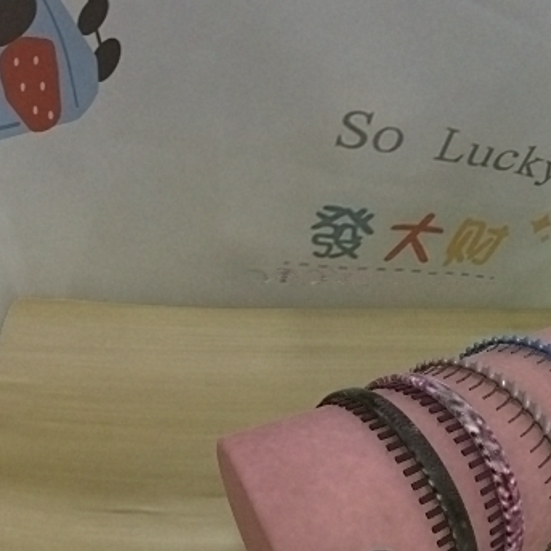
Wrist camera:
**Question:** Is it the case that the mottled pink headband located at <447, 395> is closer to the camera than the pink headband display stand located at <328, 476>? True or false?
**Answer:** False.

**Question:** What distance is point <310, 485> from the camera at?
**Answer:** I'd estimate 13.4cm.

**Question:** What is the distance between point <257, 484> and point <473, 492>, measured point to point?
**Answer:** Best guess: 7.6cm.

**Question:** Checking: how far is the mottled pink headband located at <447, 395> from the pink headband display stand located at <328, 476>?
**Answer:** approx 5.9cm

